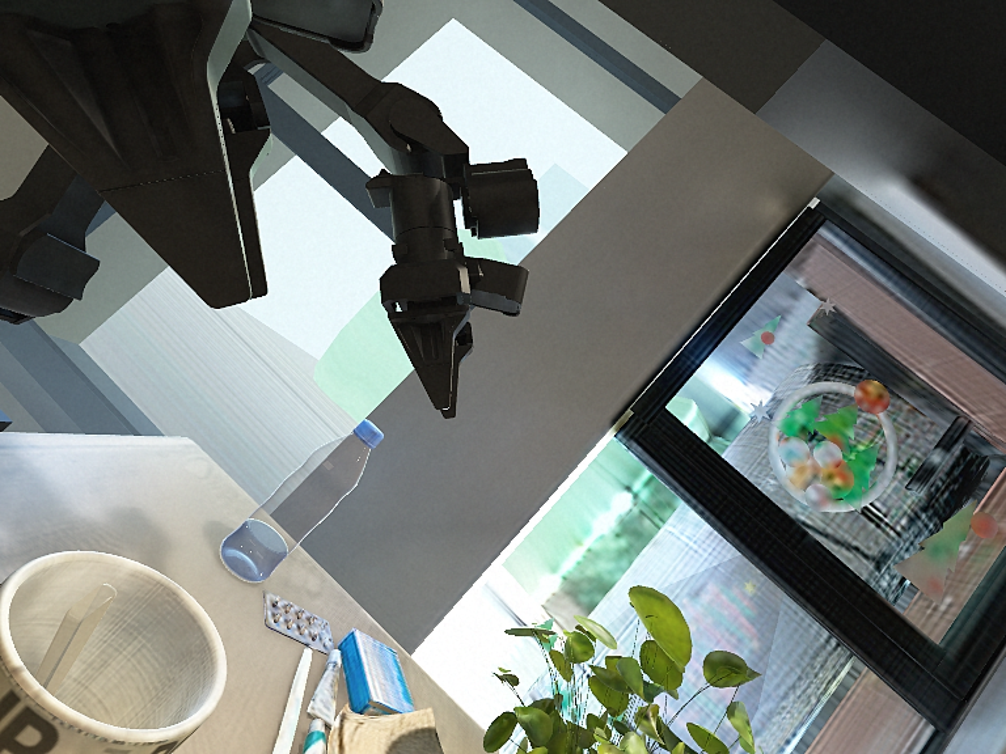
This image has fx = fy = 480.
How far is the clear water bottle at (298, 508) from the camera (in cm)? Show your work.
True size ≈ 6.2 cm
Edge pixels: (277, 487), (316, 526)
Size in the image = √((316 − 277)² + (526 − 487)²) = 55 px
Distance from the camera = focal length × true size ÷ size in the image = 480 × 6.2 ÷ 55 = 54.1 cm
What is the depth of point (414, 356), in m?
0.357
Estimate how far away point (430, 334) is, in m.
0.363
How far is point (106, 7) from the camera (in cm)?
10.1
